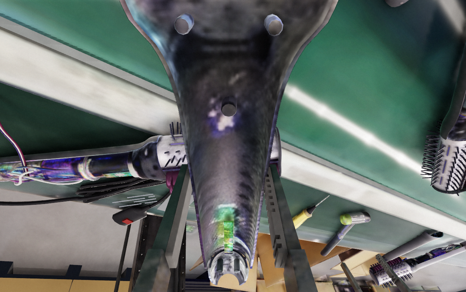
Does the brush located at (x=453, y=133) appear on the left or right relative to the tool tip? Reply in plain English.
To line up with the brush located at (x=453, y=133), the gripper must shift right.
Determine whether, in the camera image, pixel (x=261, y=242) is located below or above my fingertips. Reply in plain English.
In the camera image, pixel (x=261, y=242) is below the fingertips.
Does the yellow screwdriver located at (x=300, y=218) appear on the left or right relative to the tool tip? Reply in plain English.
To line up with the yellow screwdriver located at (x=300, y=218), the gripper must shift right.
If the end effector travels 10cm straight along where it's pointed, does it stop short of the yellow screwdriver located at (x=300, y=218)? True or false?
True.
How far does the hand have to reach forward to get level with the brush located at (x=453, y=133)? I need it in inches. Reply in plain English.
For the fingertips to be even with the brush located at (x=453, y=133), the arm must advance 5.9in.
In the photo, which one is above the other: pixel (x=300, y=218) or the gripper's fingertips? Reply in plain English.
The gripper's fingertips appear above pixel (x=300, y=218) in the photo.
